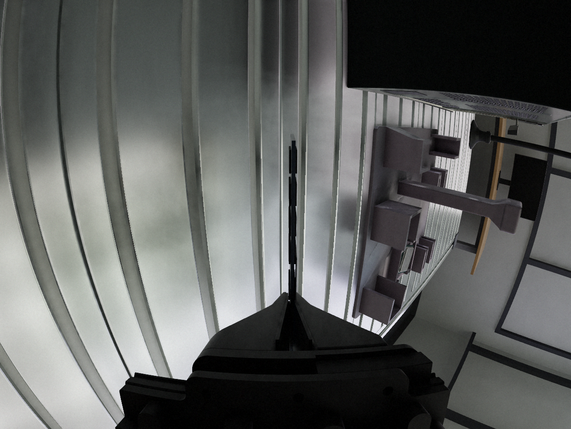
depth of the memory module at <293, 153>
Depth: 4.1 inches.
From the camera, how far is the parts holder tray at <407, 199>?
The depth is 13.7 inches.
Can you tell how far pixel <487, 28> is from the camera?
It's roughly 4.9 inches from the lens.
Find the distance between pixel <83, 307> and the camera.
4.3 inches.
Are the camera and pixel <182, 42> separated by more than 8 inches?
No.
Tell me the distance between the camera and pixel <341, 115>.
Close to 8.4 inches.
Distance from camera: which is greater, pixel <97, 110> or pixel <227, 170>?
Pixel <227, 170>, by depth.
